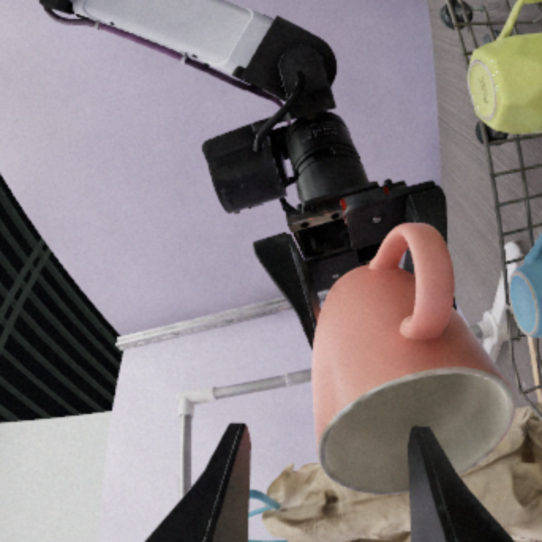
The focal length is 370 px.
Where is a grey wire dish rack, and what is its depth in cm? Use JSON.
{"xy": [459, 19], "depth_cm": 27.9}
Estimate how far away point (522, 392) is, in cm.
34.9
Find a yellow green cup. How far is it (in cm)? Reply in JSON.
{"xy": [526, 103], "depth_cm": 20.5}
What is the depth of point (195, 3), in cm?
22.6
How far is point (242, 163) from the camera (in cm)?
28.4
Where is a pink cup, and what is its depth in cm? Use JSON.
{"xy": [451, 384], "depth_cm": 18.3}
